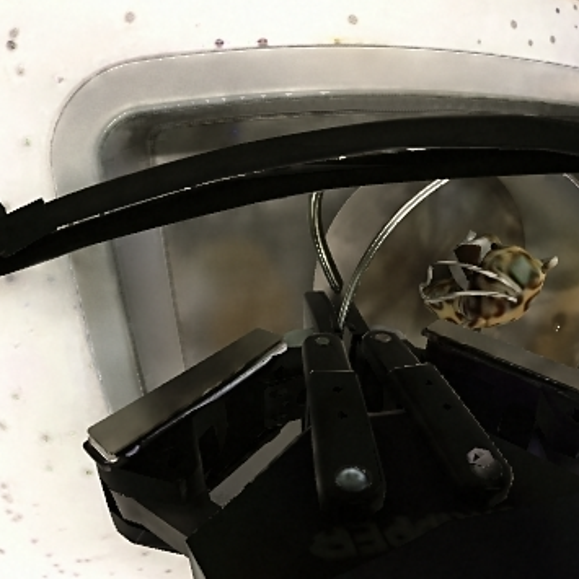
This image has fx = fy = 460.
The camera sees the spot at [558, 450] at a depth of 0.091m.
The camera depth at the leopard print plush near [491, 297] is 0.165m.
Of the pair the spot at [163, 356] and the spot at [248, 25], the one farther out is the spot at [163, 356].
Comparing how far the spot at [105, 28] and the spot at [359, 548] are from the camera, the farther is the spot at [105, 28].
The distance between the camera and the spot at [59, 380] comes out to 0.141m.
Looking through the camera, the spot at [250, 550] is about 0.068m away.
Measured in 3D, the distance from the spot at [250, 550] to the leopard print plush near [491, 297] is 0.135m.
